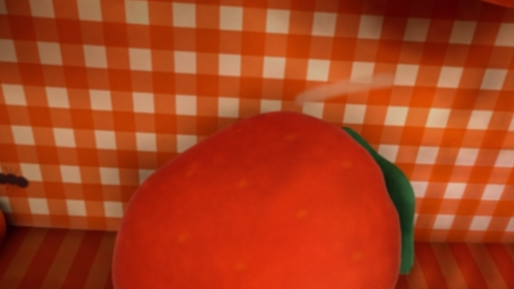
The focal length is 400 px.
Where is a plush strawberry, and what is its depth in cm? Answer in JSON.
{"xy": [235, 242], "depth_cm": 6.5}
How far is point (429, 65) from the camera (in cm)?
9.5
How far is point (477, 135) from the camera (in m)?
0.104
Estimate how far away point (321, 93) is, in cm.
9.9
